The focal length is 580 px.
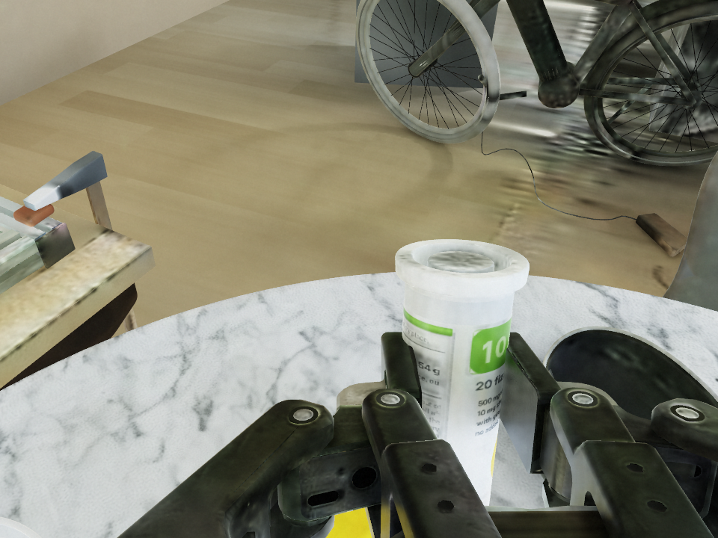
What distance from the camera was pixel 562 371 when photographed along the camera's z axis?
0.46 m

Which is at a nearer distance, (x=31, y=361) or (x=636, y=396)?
(x=636, y=396)

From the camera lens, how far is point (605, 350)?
17.70 inches

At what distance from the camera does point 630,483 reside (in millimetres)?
90

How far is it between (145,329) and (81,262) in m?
0.16

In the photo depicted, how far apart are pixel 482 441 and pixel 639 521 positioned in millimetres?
76

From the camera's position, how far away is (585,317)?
0.52 meters

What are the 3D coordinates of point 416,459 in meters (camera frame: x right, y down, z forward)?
(0.009, 0.031, 0.094)

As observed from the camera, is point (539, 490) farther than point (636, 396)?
No

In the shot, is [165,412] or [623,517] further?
[165,412]

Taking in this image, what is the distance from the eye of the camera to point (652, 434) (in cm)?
12.0

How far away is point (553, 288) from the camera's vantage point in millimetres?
550

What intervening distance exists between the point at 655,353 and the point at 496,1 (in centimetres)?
172.5

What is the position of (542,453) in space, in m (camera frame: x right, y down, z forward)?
(0.041, 0.042, 0.134)

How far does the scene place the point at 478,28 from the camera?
74.65 inches

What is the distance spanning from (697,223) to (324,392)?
828mm

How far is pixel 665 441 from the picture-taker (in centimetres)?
11.8

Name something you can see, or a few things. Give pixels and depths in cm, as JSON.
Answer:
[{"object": "bicycle", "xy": [531, 14], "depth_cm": 189.9}, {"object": "charger", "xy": [659, 232], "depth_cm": 191.1}]
